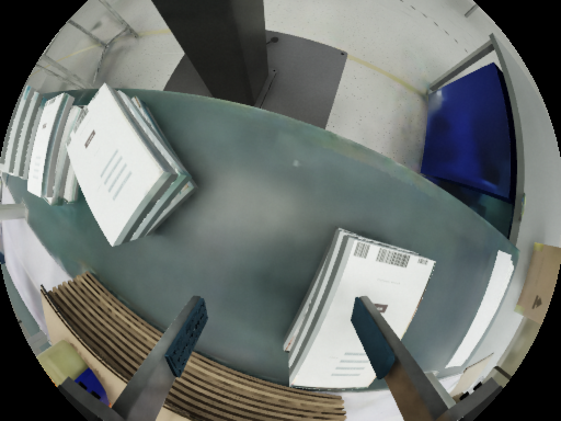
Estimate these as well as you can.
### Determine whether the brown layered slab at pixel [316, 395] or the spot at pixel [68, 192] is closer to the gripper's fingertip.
The brown layered slab at pixel [316, 395]

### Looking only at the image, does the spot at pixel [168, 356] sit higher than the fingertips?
No

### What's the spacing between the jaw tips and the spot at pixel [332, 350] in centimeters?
7.1 cm

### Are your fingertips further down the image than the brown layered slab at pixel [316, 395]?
No

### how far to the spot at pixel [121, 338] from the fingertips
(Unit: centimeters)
22.2 cm

